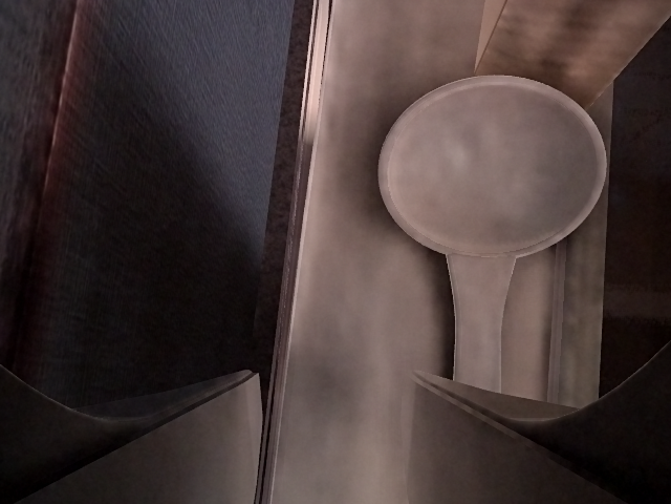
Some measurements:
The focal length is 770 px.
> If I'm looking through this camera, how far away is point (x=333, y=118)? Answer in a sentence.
The camera depth at point (x=333, y=118) is 0.150 meters.
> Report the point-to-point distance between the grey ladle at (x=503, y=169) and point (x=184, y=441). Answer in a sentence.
Between the grey ladle at (x=503, y=169) and point (x=184, y=441), the distance is 0.092 meters.
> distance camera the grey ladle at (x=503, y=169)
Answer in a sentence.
Along the camera's viewing axis, the grey ladle at (x=503, y=169) is 0.144 meters out.
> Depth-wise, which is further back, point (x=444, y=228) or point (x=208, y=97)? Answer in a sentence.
Comparing point (x=444, y=228) with point (x=208, y=97), the object at greater depth is point (x=208, y=97).
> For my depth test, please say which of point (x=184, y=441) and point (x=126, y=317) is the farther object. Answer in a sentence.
Of point (x=184, y=441) and point (x=126, y=317), the one farther from the camera is point (x=126, y=317).
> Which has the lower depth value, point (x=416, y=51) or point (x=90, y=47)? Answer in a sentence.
Checking point (x=416, y=51) against point (x=90, y=47), the one with less depth is point (x=416, y=51).
